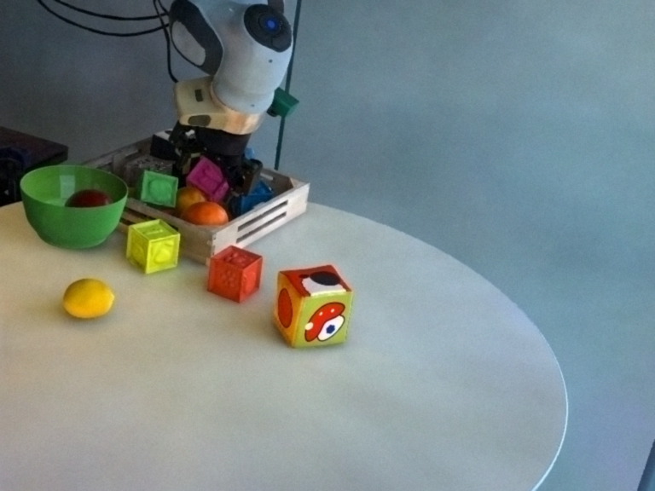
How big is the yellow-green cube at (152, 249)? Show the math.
Physical size ≈ 8.1 cm
Edges: (150, 272), (155, 219)
Size in pixels = sqrt((155 - 150)^2 + (272 - 219)^2) = 53 px
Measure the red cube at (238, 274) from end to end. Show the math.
Physical size ≈ 7.6 cm
Edges: (208, 271), (260, 277)
Size in pixels = sqrt((260 - 208)^2 + (277 - 271)^2) = 52 px
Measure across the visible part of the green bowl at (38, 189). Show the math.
Physical size ≈ 13.9 cm
Edges: (23, 206), (124, 206)
Size in pixels = 124 - 23 = 101 px
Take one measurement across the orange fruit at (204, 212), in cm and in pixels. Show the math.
Physical size ≈ 6.5 cm
Edges: (181, 214), (225, 212)
Size in pixels = sqrt((225 - 181)^2 + (214 - 212)^2) = 44 px
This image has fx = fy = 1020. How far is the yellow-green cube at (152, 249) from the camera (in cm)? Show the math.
Depth = focal length * physical size / size in pixels = 1020 * 8.1 / 53 = 155.9 cm
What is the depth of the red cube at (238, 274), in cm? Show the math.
Depth = focal length * physical size / size in pixels = 1020 * 7.6 / 52 = 149.1 cm
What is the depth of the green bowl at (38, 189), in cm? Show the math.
Depth = focal length * physical size / size in pixels = 1020 * 13.9 / 101 = 140.4 cm
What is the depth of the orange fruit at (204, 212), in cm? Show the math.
Depth = focal length * physical size / size in pixels = 1020 * 6.5 / 44 = 150.7 cm
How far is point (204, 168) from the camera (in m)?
1.593
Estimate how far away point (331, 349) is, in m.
1.345
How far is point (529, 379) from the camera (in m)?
1.350
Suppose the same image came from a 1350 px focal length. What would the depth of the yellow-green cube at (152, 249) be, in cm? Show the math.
Depth = focal length * physical size / size in pixels = 1350 * 8.1 / 53 = 206.3 cm
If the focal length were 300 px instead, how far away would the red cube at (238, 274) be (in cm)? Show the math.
Depth = focal length * physical size / size in pixels = 300 * 7.6 / 52 = 43.8 cm
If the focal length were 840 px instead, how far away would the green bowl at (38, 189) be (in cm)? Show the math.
Depth = focal length * physical size / size in pixels = 840 * 13.9 / 101 = 115.6 cm
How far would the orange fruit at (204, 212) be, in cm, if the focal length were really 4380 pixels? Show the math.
Depth = focal length * physical size / size in pixels = 4380 * 6.5 / 44 = 647.0 cm
